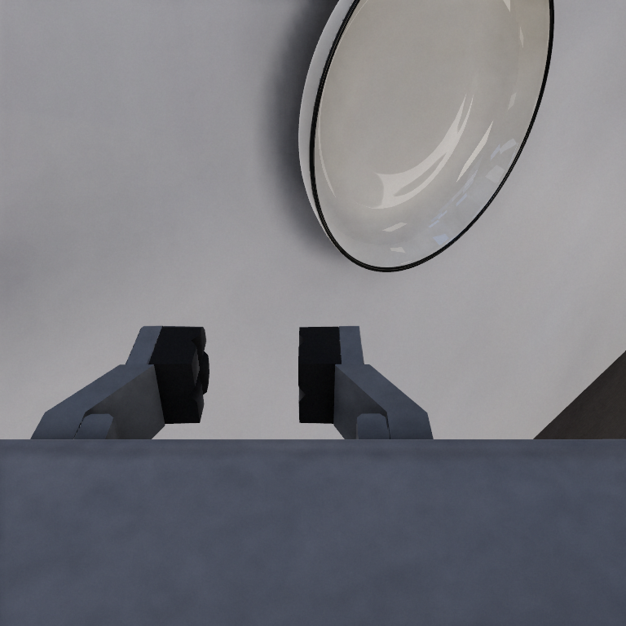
As far as I can tell, pixel [436, 575] is 7.9 centimeters from the camera.
The distance between the lens and pixel [158, 359] is 13.2 centimeters.
Measured from the camera, the white plate seen at [385, 90] is 31.0 centimeters away.
With pixel [377, 436] set to zero depth, pixel [557, 111] sits at 33.9 centimeters.
The extra depth of pixel [408, 365] over pixel [394, 254] is 13.2 centimeters.
From pixel [408, 365] to the white plate seen at [385, 90] it is 24.2 centimeters.
